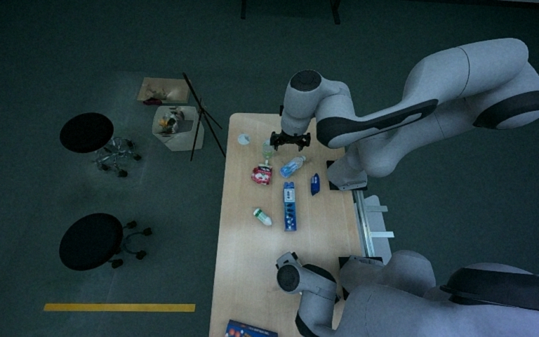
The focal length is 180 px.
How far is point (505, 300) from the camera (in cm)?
23.0
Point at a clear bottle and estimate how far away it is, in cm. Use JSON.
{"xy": [288, 168], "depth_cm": 97.2}
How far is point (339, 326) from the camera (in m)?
0.39
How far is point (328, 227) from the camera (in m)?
0.93
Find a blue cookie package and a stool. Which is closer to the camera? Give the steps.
Blue cookie package: pixel (289, 203), depth ~ 91.1 cm
Stool: pixel (88, 128), depth ~ 126.1 cm
Compare the depths: 91.1 < 126.1
Closer to the camera: blue cookie package
